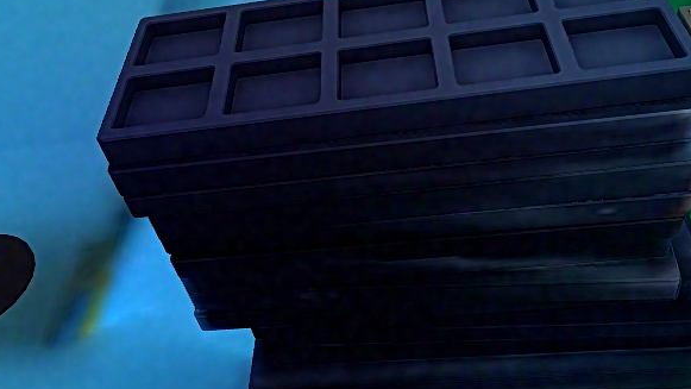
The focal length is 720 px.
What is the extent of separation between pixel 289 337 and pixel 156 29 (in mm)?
279

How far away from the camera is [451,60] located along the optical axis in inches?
18.53

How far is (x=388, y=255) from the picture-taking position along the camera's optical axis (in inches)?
21.09

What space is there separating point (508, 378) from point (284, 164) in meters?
0.29

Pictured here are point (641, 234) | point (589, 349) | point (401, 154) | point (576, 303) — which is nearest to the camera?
point (401, 154)

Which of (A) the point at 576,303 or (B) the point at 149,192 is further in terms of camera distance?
(A) the point at 576,303

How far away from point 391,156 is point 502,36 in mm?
116

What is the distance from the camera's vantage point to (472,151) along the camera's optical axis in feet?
1.52

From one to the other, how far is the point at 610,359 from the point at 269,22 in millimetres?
397

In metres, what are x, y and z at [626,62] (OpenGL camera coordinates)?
(0.179, 0.084, -0.462)

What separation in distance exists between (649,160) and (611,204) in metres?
0.04

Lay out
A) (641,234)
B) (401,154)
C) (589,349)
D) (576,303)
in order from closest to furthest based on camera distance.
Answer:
(401,154) → (641,234) → (576,303) → (589,349)

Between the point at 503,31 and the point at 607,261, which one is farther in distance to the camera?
the point at 607,261

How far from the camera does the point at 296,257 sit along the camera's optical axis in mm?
540

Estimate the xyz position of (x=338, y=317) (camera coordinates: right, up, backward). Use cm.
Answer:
(-0.6, -10.1, -59.6)

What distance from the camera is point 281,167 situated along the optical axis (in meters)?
0.48

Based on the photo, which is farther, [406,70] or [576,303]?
[576,303]

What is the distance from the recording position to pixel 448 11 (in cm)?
53.6

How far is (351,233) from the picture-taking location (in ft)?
1.73

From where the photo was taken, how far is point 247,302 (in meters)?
0.59

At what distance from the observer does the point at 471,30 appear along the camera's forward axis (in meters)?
0.49

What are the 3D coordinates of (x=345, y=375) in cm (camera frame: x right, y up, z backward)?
(0.0, -16.0, -63.9)

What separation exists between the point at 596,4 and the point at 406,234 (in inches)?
8.36
